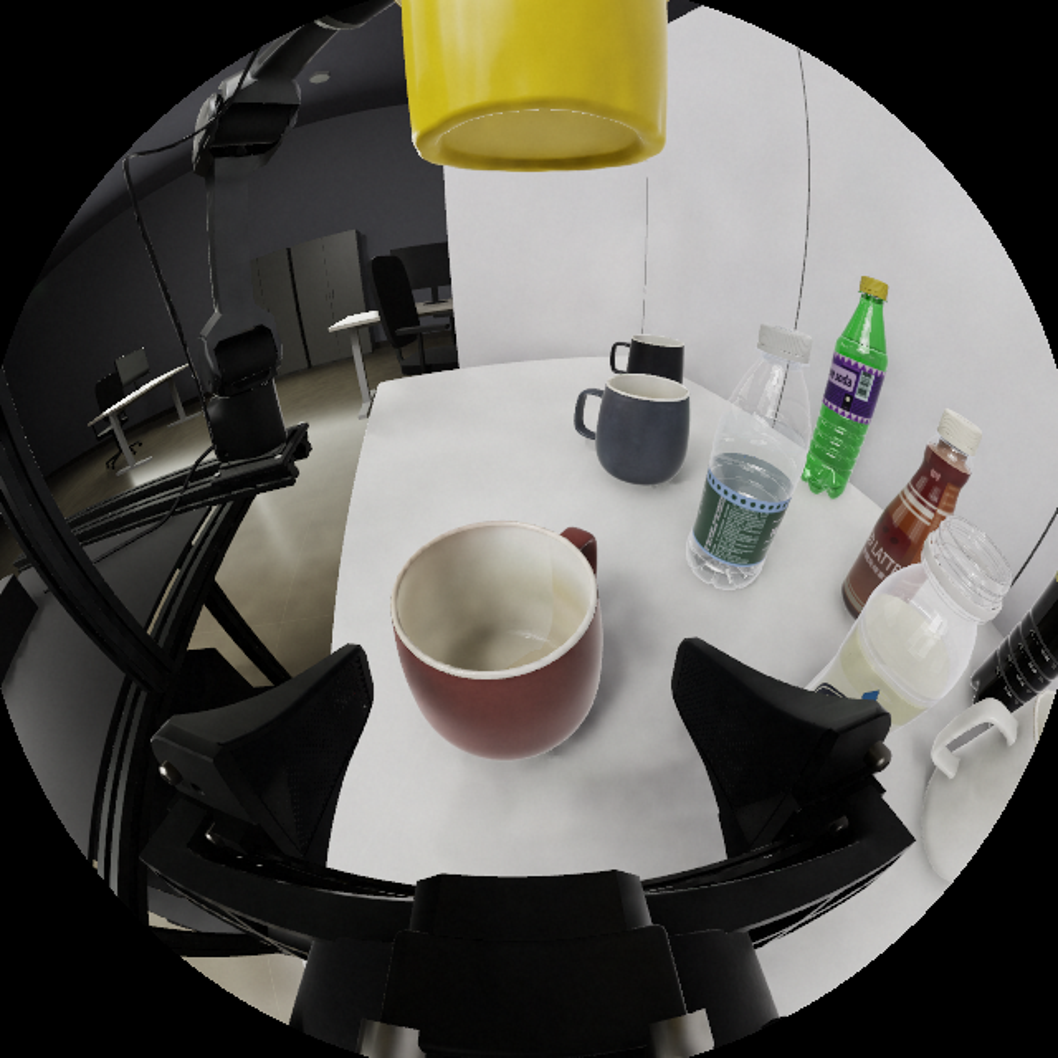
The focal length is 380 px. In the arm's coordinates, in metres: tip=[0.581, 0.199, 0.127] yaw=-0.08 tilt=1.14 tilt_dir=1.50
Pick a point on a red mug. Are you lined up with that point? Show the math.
Red mug: at (491, 597)
Spot straight below the gripper: (530, 746)
Error right in the picture ~ -0.018 m
Error up in the picture ~ 0.077 m
Picture right, in the arm's axes = (cos(yaw), sin(yaw)) = (cos(-0.08), sin(-0.08)) = (0.997, -0.080)
Picture up, in the arm's axes = (-sin(yaw), cos(yaw)) = (0.080, 0.997)
Move = error right * picture right + error up * picture up = -0.018 * (0.997, -0.080) + 0.077 * (0.080, 0.997) = (-0.012, 0.078) m
Goal = tip + move = (0.581, 0.199) + (-0.012, 0.078) = (0.569, 0.277) m
Length of the move = sqrt((-0.012)**2 + 0.078**2) = 0.079 m
Lined up (within 0.02 m)? 0.079 >= 0.02, so no
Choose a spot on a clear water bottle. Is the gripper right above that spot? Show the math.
Clear water bottle: at (752, 460)
Spot straight below the gripper: (530, 746)
Error right in the picture ~ 0.127 m
Error up in the picture ~ 0.100 m
Picture right, in the arm's axes = (cos(yaw), sin(yaw)) = (cos(-0.08), sin(-0.08)) = (0.997, -0.080)
Picture up, in the arm's axes = (-sin(yaw), cos(yaw)) = (0.080, 0.997)
Move = error right * picture right + error up * picture up = 0.127 * (0.997, -0.080) + 0.100 * (0.080, 0.997) = (0.135, 0.090) m
Goal = tip + move = (0.581, 0.199) + (0.135, 0.090) = (0.716, 0.289) m
Length of the move = sqrt(0.135**2 + 0.090**2) = 0.162 m
Lined up (within 0.02 m)? 0.162 >= 0.02, so no
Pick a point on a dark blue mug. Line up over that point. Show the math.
Dark blue mug: at (640, 415)
Spot straight below the gripper: (530, 746)
Error right in the picture ~ 0.101 m
Error up in the picture ~ 0.230 m
Picture right, in the arm's axes = (cos(yaw), sin(yaw)) = (cos(-0.08), sin(-0.08)) = (0.997, -0.080)
Picture up, in the arm's axes = (-sin(yaw), cos(yaw)) = (0.080, 0.997)
Move = error right * picture right + error up * picture up = 0.101 * (0.997, -0.080) + 0.230 * (0.080, 0.997) = (0.119, 0.221) m
Goal = tip + move = (0.581, 0.199) + (0.119, 0.221) = (0.700, 0.420) m
Length of the move = sqrt(0.119**2 + 0.221**2) = 0.251 m
Lined up before moving (within 0.02 m)? 0.251 >= 0.02, so no
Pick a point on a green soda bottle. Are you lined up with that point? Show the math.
Green soda bottle: at (830, 448)
Spot straight below the gripper: (530, 746)
Error right in the picture ~ 0.315 m
Error up in the picture ~ 0.213 m
Picture right, in the arm's axes = (cos(yaw), sin(yaw)) = (cos(-0.08), sin(-0.08)) = (0.997, -0.080)
Picture up, in the arm's axes = (-sin(yaw), cos(yaw)) = (0.080, 0.997)
Move = error right * picture right + error up * picture up = 0.315 * (0.997, -0.080) + 0.213 * (0.080, 0.997) = (0.331, 0.187) m
Goal = tip + move = (0.581, 0.199) + (0.331, 0.187) = (0.912, 0.386) m
Length of the move = sqrt(0.331**2 + 0.187**2) = 0.380 m
Lined up (within 0.02 m)? 0.380 >= 0.02, so no
